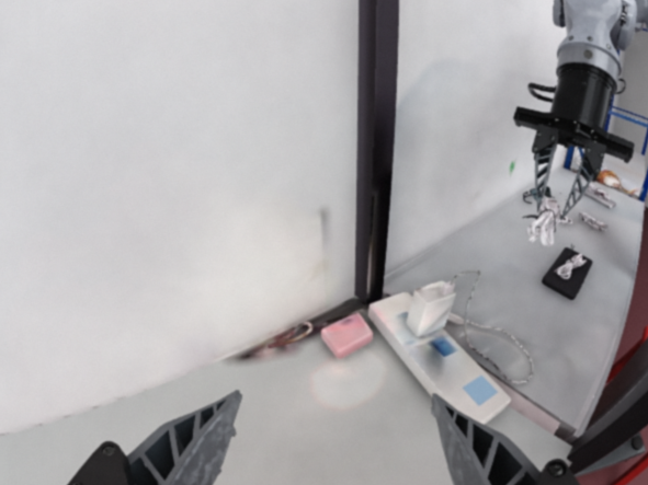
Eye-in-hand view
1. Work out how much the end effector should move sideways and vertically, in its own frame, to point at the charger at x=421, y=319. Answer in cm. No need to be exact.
right 9 cm and down 6 cm
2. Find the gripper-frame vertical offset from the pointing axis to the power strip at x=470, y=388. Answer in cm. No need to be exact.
down 13 cm
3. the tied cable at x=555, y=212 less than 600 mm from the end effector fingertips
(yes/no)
yes
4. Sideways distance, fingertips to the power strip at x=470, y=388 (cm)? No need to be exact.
right 14 cm
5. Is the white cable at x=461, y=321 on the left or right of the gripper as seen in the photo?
right
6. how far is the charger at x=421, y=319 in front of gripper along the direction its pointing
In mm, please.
approx. 217 mm
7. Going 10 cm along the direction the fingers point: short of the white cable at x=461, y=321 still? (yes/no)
yes
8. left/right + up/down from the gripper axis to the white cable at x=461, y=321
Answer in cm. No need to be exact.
right 16 cm and down 10 cm
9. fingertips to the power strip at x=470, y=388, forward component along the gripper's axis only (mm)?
approx. 154 mm
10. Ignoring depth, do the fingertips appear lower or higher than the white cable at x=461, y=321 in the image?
lower
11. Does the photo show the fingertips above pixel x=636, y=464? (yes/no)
yes
